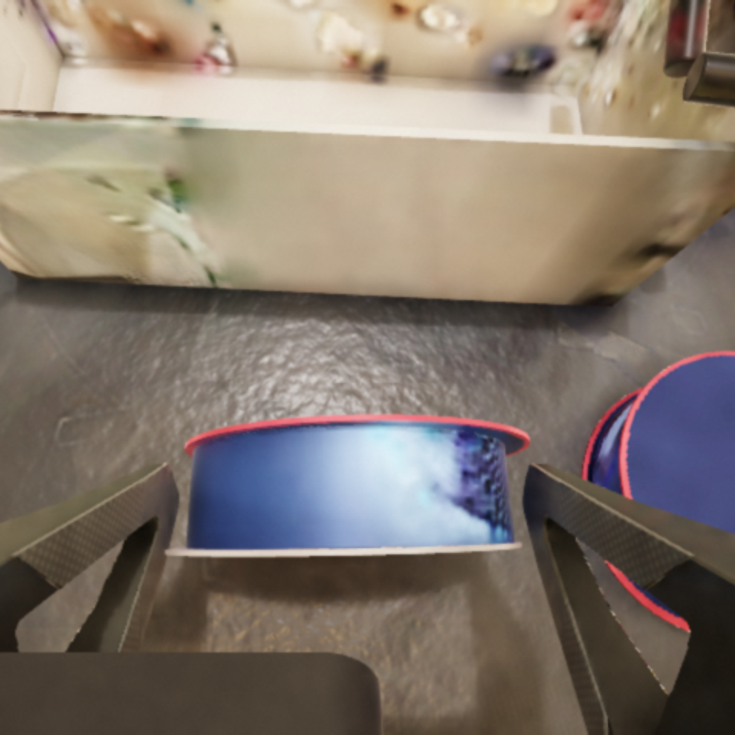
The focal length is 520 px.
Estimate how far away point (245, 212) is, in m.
0.170
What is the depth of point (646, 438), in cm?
18.1
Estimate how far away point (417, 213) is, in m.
0.169
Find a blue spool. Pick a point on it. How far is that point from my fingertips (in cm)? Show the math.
Where the fingertips would meet: at (350, 485), depth ≈ 13.5 cm
Blue spool: at (311, 503), depth ≈ 10.9 cm
Forward = object depth - fingertip depth = 10.9 - 13.5 = -2.6 cm
Right of the fingertips ≈ -0.8 cm
Down from the fingertips ≈ -0.2 cm
Total distance = √(forward² + right² + down²) = √((-2.6)² + (-0.8)² + (-0.2)²) = 2.7 cm
